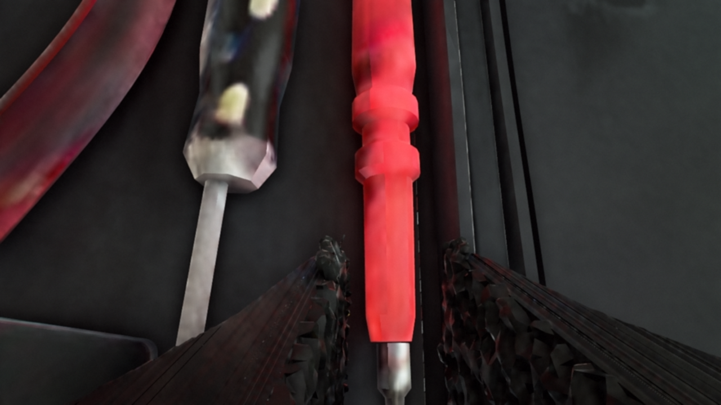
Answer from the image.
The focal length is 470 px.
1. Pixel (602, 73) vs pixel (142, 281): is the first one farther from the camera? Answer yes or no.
Yes.
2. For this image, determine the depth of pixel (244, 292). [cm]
10.3 cm.
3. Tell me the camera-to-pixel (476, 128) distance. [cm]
11.7 cm.
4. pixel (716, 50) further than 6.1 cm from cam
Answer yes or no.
Yes.
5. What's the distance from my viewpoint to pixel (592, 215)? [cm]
12.3 cm.
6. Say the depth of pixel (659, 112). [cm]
13.8 cm.
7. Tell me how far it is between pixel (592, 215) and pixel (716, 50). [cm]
7.8 cm.
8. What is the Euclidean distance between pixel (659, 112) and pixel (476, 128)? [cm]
6.3 cm.
